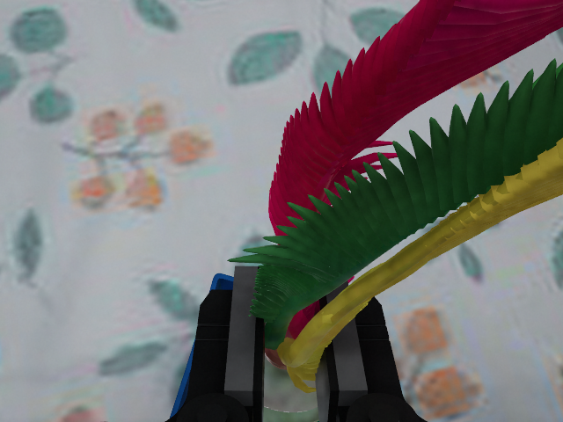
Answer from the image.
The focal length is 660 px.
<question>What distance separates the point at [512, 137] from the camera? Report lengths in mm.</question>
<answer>About 53 millimeters</answer>
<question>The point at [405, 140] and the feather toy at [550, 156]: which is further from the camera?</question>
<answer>The point at [405, 140]</answer>
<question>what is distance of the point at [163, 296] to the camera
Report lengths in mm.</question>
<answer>About 289 millimeters</answer>
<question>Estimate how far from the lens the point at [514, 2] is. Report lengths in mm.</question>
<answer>About 66 millimeters</answer>
